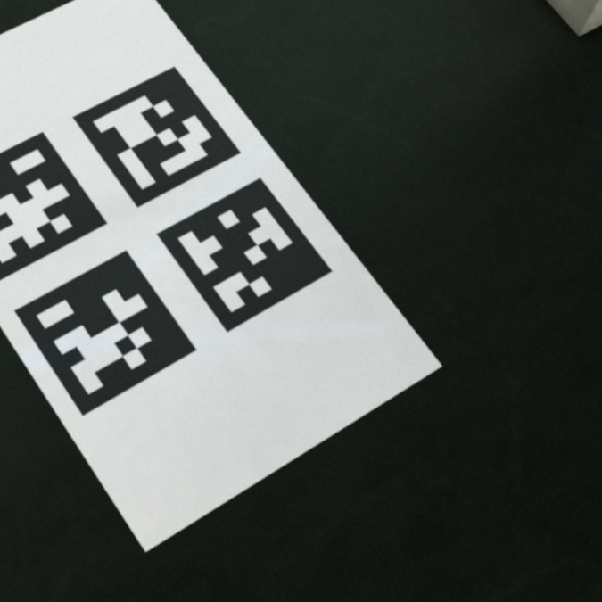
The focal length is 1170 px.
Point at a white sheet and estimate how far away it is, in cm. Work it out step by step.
Location: (249, 351)
Edges: (1, 328), (274, 153)
Size in the image = √((274 − 1)² + (328 − 153)²) = 324 px
True size ≈ 12.7 cm
Distance from the camera = focal length × true size ÷ size in the image = 1170 × 12.7 ÷ 324 = 45.9 cm
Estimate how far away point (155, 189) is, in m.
0.447
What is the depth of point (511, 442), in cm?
41.4
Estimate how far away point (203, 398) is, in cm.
41.3
